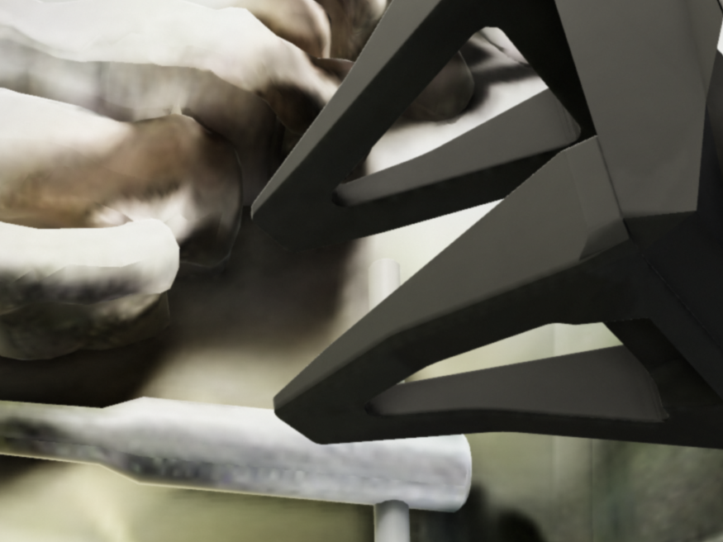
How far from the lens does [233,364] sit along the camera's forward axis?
1.007 feet

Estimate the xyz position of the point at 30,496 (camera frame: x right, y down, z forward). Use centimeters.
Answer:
(-6.3, 4.3, 28.4)

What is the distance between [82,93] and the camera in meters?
0.29

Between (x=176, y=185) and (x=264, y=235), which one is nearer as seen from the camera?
(x=176, y=185)

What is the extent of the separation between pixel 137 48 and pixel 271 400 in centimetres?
7.6

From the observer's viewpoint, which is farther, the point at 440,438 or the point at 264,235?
the point at 264,235

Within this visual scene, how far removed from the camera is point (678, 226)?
19.5 cm

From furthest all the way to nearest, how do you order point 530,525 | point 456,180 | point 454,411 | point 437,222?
point 437,222 → point 530,525 → point 456,180 → point 454,411

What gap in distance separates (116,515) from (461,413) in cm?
7.6

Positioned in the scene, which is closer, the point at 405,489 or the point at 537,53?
the point at 537,53

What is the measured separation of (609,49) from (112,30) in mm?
104

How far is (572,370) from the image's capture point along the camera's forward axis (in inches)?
9.85

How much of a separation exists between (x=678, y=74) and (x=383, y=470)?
0.345 ft

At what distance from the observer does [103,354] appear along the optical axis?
0.30 meters

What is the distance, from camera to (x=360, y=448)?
0.926ft

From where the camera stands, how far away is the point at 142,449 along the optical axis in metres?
0.27

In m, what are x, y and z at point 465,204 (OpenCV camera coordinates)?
(0.020, -0.013, 0.286)

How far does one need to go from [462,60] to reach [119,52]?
10.0cm

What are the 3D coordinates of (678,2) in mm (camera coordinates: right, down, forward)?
(45, -38, 215)

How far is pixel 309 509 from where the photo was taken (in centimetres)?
29.5

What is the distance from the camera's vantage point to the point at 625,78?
21.2 cm

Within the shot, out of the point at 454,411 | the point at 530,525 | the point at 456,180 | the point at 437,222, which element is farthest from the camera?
the point at 437,222

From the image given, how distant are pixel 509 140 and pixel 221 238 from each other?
61mm
